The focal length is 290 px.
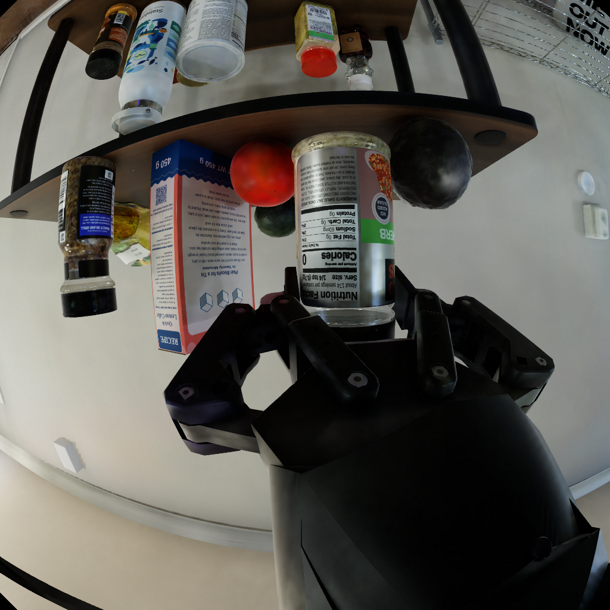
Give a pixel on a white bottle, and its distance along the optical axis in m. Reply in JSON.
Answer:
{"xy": [143, 77], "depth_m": 0.247}

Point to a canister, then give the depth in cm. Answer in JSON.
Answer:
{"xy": [233, 19], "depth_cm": 26.1}

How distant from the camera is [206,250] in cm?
21.8

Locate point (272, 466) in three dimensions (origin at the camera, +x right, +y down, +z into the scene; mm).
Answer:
(-8, 41, 65)

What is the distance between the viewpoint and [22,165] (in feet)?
0.704

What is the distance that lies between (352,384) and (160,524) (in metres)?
1.134

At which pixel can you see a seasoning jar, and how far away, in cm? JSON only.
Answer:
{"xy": [93, 240], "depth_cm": 18.1}

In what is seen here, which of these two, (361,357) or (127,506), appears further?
(127,506)

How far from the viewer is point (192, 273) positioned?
0.205 m

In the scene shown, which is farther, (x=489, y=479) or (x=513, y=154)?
(x=513, y=154)

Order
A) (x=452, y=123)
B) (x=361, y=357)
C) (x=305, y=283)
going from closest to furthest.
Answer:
(x=361, y=357)
(x=305, y=283)
(x=452, y=123)

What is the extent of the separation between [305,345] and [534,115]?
33.36 inches

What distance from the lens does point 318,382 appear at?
85 mm

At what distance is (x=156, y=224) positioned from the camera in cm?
19.9

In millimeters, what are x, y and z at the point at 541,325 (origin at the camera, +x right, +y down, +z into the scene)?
(582, 51, 545)

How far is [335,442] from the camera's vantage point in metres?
0.066

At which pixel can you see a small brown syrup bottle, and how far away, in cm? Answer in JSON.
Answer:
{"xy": [350, 52], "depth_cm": 36.2}

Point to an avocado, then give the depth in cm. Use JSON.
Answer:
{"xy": [442, 162], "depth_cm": 14.1}

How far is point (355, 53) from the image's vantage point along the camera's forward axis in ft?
1.183

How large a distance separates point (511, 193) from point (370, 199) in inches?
24.17

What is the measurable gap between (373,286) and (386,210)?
3.9cm

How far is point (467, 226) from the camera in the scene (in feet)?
1.744
